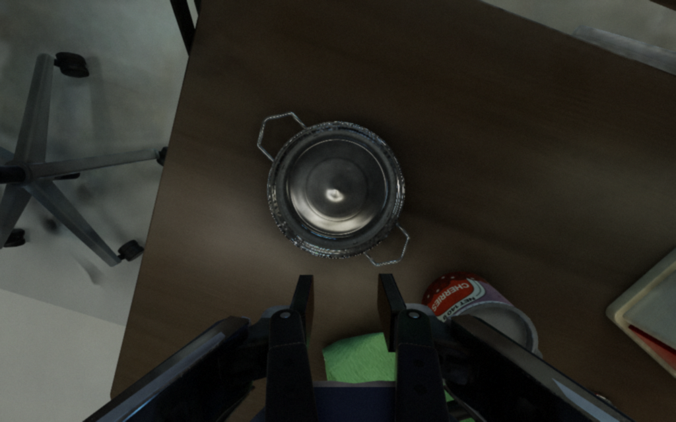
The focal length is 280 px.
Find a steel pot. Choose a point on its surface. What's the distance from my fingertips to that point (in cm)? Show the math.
Where the fingertips would meet: at (345, 290), depth ≈ 15.4 cm
Steel pot: at (313, 177), depth ≈ 22.8 cm
Ahead = object depth - fingertip depth = 22.8 - 15.4 = 7.4 cm
Right of the fingertips ≈ -2.4 cm
Down from the fingertips ≈ -7.2 cm
Straight-line distance = √(ahead² + right² + down²) = √(7.4² + (-2.4)² + (-7.2)²) = 10.6 cm
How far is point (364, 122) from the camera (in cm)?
22.1
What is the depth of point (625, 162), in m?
0.22
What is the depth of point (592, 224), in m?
0.23
